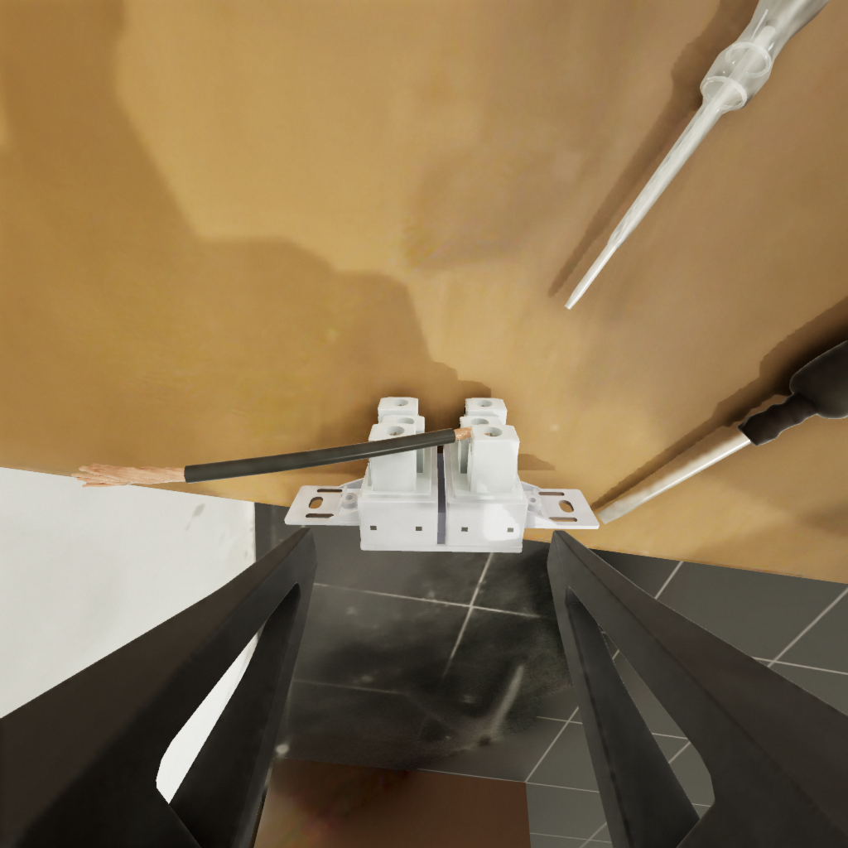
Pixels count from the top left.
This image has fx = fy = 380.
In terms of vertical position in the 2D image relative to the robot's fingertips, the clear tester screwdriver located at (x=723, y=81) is further up.
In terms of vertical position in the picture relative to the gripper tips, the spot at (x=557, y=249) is further up.
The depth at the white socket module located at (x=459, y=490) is 10.7 cm.
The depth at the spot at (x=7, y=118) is 9.5 cm.
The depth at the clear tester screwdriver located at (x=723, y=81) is 8.2 cm.
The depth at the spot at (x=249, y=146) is 9.7 cm.
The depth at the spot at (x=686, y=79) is 9.0 cm.
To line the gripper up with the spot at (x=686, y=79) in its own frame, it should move 6.0 cm to the right and 11.3 cm up.
